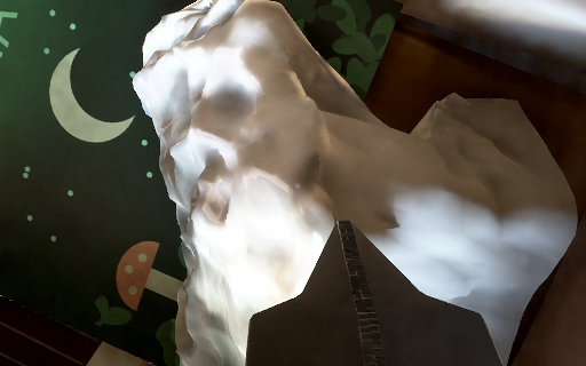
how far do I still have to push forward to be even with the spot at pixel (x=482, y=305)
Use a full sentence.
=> The approach depth from the fingertips to the spot at pixel (x=482, y=305) is about 13.2 cm.
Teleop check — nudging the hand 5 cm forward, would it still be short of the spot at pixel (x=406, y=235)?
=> yes
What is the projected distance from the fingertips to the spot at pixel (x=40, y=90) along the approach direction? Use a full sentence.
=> Projected onto the approach axis, the distance from the fingertips to the spot at pixel (x=40, y=90) comes to 21.7 cm.
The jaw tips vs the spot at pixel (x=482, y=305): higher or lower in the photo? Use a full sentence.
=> The jaw tips are higher in the photo.
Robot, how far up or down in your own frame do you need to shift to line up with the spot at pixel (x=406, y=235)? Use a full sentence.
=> The up/down move of the end effector in its own frame that lines it up with the spot at pixel (x=406, y=235) is 5.7 cm down.
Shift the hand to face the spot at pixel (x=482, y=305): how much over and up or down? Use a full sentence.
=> To center the spot at pixel (x=482, y=305) on the tool axis, the gripper moves 7.0 cm to the right and 11.1 cm down.
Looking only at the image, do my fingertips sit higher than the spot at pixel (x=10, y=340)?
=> Yes.
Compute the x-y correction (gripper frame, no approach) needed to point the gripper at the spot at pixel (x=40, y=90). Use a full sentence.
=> To line the gripper up with the spot at pixel (x=40, y=90) in its own frame, it should move 13.0 cm to the left and 4.5 cm down.
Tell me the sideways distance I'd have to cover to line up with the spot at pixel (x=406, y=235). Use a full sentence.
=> In the left-right direction, the spot at pixel (x=406, y=235) is displaced from the claw by 3.0 cm to the right.
